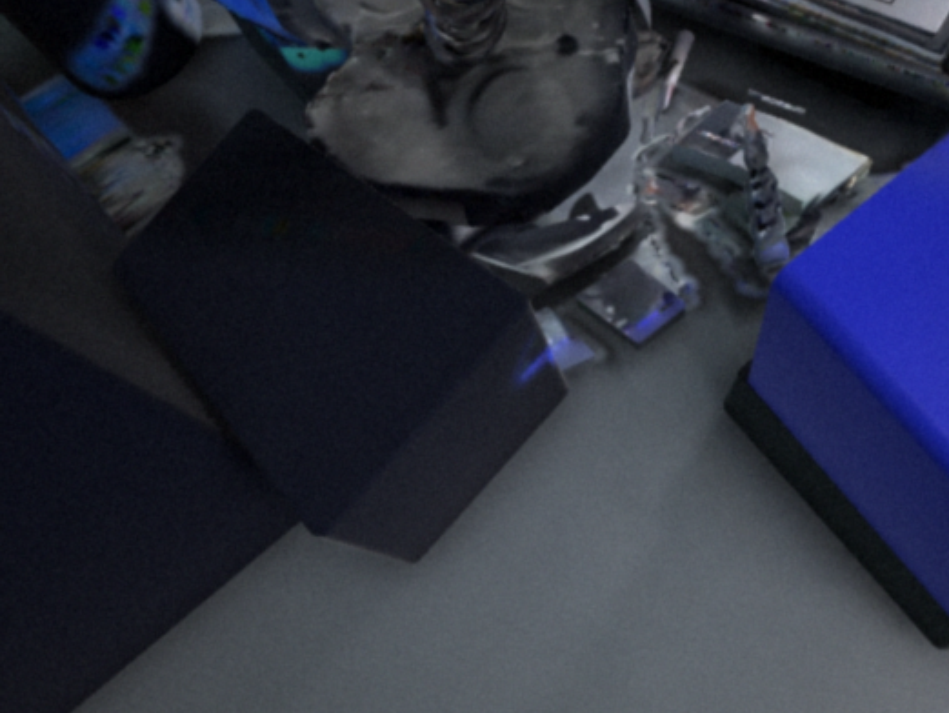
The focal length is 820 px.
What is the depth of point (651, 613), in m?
0.218
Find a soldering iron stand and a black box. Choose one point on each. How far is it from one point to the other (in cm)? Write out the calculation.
Soldering iron stand: pixel (466, 79), depth ≈ 22.2 cm
Black box: pixel (379, 308), depth ≈ 18.0 cm
Gap in the image plane ≈ 7.1 cm
Depth gap = 22.2 − 18.0 = 4.2 cm
Distance = √(gap in the image plane² + depth gap²) = √(7.1² + 4.2²) = 8.2 cm
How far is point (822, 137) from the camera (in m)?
0.241
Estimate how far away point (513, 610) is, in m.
0.222
